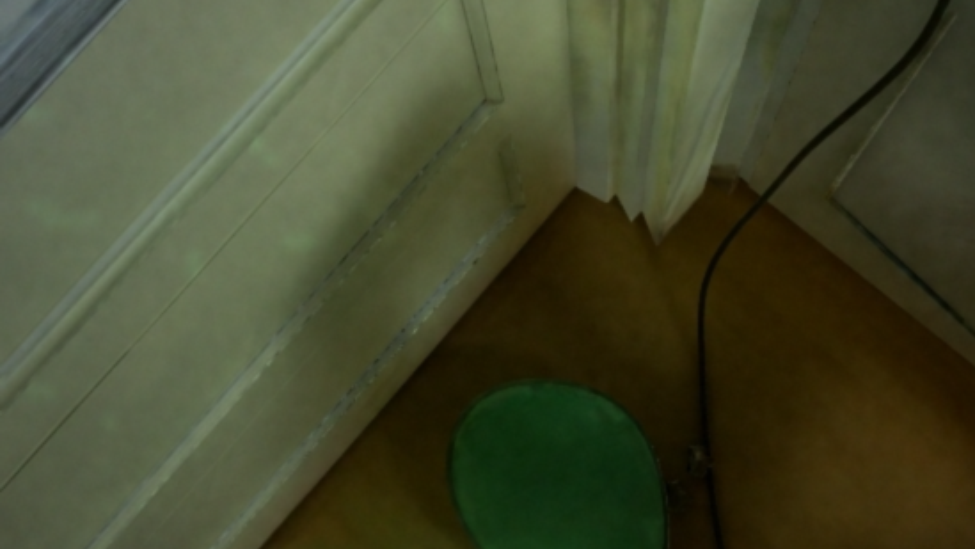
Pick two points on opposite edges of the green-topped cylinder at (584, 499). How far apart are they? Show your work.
Physical size: about 22.9 cm
Edge pixels: (456, 499), (662, 499)
Apparent size = 662 - 456 = 206 px
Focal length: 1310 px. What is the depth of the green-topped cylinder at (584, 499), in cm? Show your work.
Depth = focal length * physical size / apparent size = 1310 * 22.9 / 206 = 145.6 cm
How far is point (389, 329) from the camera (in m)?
1.496
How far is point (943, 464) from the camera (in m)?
1.678
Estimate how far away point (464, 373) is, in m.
1.718
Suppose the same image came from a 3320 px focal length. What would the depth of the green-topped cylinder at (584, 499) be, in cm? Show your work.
Depth = focal length * physical size / apparent size = 3320 * 22.9 / 206 = 369.1 cm
